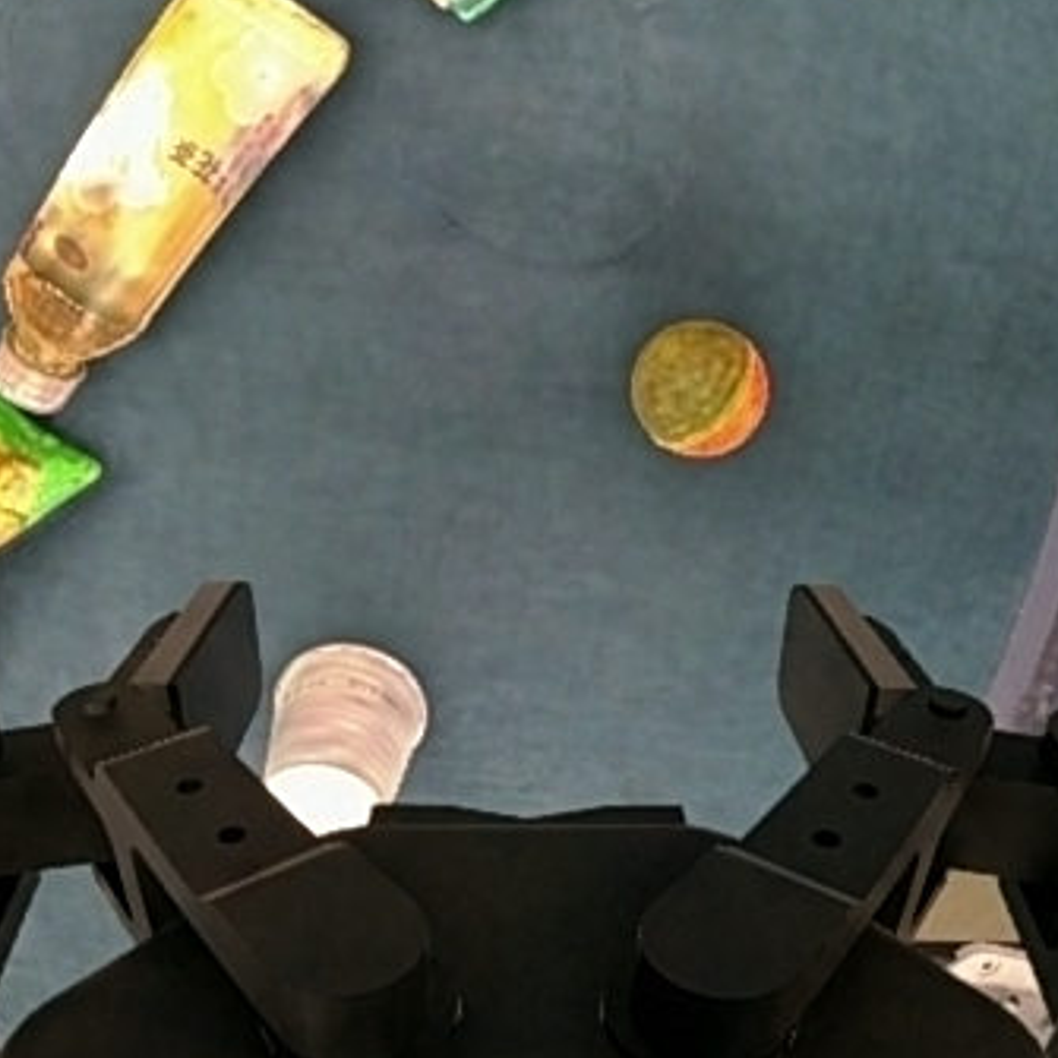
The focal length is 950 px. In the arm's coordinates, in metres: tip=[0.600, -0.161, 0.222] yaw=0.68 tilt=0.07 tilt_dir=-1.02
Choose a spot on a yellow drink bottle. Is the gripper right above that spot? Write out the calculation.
Yellow drink bottle: at (165, 197)
Spot straight below the gripper: (519, 326)
Error right in the picture ≈ -0.123 m
Error up in the picture ≈ 0.063 m
Picture right, in the arm's axes = (cos(yaw), sin(yaw)) = (cos(0.68), sin(0.68)) = (0.778, 0.629)
Picture up, in the arm's axes = (-sin(yaw), cos(yaw)) = (-0.629, 0.778)
Move = error right · picture right + error up · picture up = -0.123 · (0.778, 0.629) + 0.063 · (-0.629, 0.778) = (-0.135, -0.028) m
Target = tip + move = (0.600, -0.161) + (-0.135, -0.028) = (0.465, -0.189) m
Distance to move = √((-0.135)² + (-0.028)²) = 0.138 m
Lined up (within 0.02 m)? 0.138 ≥ 0.02, so no
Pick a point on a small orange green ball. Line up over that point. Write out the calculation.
Small orange green ball: at (683, 405)
Spot straight below the gripper: (519, 326)
Error right in the picture ≈ 0.060 m
Error up in the picture ≈ -0.019 m
Picture right, in the arm's axes = (cos(yaw), sin(yaw)) = (cos(0.68), sin(0.68)) = (0.778, 0.629)
Picture up, in the arm's axes = (-sin(yaw), cos(yaw)) = (-0.629, 0.778)
Move = error right · picture right + error up · picture up = 0.060 · (0.778, 0.629) + (-0.019) · (-0.629, 0.778) = (0.059, 0.023) m
Target = tip + move = (0.600, -0.161) + (0.059, 0.023) = (0.659, -0.138) m
Distance to move = √(0.059² + 0.023²) = 0.063 m
Lined up before moving (within 0.02 m)? 0.063 ≥ 0.02, so no
